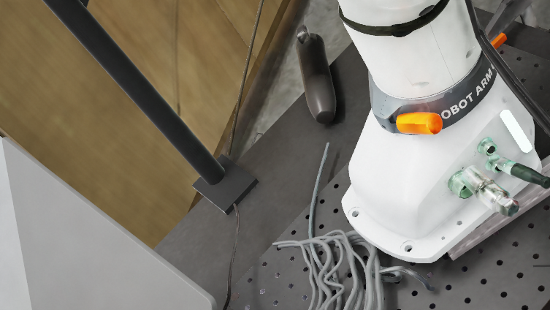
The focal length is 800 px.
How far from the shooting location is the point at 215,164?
1051mm

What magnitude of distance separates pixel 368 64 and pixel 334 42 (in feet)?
5.415

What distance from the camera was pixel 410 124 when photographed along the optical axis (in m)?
0.738

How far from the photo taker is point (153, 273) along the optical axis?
58.2 centimetres

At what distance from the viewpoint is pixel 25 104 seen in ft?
5.236

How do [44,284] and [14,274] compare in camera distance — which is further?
[14,274]

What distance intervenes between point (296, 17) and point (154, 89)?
5.319ft

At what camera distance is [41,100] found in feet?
5.339

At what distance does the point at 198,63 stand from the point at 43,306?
128.9 centimetres

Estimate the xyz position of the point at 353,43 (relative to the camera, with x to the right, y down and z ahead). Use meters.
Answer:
(0.109, -0.156, 1.124)

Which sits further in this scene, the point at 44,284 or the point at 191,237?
the point at 191,237

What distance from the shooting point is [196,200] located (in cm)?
208.9

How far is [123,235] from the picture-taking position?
60.2 cm

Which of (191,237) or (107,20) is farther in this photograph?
(107,20)

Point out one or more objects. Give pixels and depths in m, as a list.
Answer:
- black cylinder [324, 91]: 1.039 m

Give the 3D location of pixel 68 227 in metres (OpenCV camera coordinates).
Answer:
(-0.178, 0.062, 0.690)

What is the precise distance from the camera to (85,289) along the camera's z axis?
0.703 m

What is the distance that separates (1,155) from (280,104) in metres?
1.059
